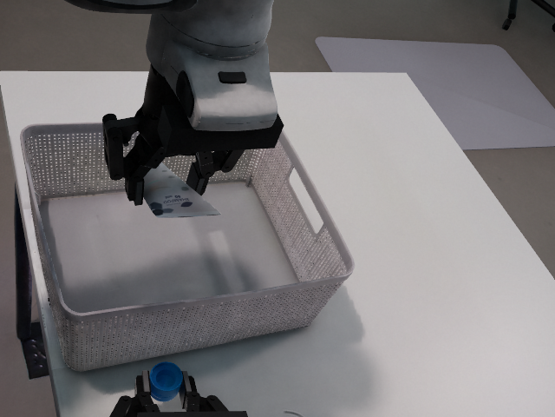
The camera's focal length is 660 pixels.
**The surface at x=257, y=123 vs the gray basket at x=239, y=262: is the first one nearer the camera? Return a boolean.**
True

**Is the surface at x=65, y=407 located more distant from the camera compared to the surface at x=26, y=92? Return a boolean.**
False

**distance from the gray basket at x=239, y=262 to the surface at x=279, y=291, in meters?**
0.166 m.

